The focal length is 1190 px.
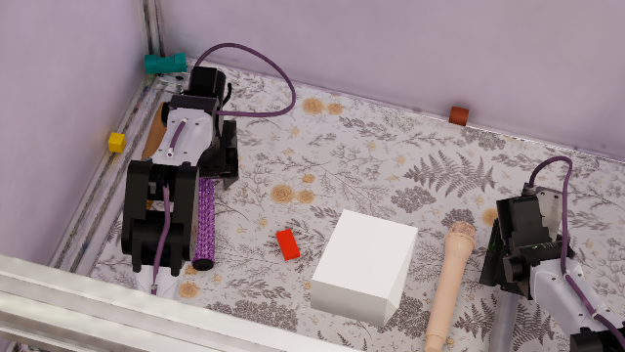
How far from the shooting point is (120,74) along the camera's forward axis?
2121 millimetres

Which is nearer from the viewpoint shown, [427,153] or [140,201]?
[140,201]

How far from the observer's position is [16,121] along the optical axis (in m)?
1.73

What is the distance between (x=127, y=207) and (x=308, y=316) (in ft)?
1.48

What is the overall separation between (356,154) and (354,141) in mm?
29

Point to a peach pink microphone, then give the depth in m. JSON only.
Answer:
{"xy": [461, 242], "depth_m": 1.923}

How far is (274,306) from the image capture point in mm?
1898

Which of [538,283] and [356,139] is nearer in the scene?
[538,283]

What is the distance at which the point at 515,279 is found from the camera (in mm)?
1563

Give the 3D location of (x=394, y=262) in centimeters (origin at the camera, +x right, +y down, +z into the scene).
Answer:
(5.2, 5.6, 76.8)

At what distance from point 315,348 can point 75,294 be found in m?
0.16

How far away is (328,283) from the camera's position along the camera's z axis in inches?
30.07

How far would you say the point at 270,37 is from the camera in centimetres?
213.6

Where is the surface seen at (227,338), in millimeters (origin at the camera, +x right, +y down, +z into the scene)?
(-53, 102, 746)

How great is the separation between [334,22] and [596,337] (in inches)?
34.67

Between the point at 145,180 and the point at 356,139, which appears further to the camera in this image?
the point at 356,139

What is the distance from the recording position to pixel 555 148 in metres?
2.13

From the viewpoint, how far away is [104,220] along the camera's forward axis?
2.01 meters
